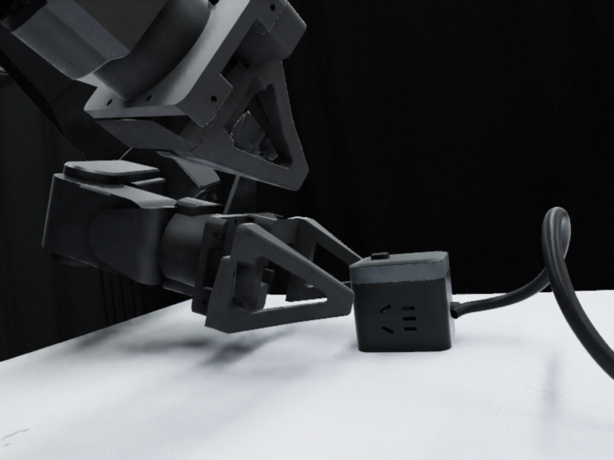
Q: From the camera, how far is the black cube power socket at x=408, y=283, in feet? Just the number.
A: 1.1
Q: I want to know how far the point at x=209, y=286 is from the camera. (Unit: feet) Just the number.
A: 1.1
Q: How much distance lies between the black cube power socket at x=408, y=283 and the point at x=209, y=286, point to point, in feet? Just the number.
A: 0.4
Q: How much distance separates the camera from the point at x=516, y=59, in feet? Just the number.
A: 4.1
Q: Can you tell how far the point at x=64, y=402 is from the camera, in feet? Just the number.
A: 1.0
